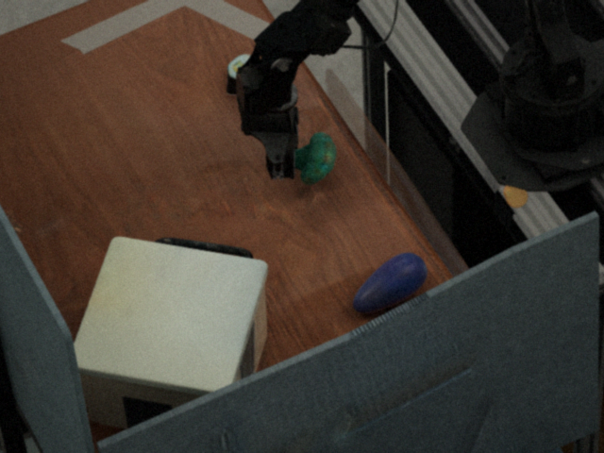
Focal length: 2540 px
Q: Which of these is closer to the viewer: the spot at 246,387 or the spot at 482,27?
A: The spot at 246,387.
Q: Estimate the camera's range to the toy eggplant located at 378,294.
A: 2.37m.
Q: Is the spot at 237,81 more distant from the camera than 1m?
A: Yes.
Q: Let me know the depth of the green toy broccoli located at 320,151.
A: 2.45m.
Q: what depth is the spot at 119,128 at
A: 2.54m.
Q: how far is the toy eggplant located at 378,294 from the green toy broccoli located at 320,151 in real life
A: 0.17m.
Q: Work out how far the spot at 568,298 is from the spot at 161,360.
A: 0.39m.
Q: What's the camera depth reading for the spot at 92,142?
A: 2.53m.
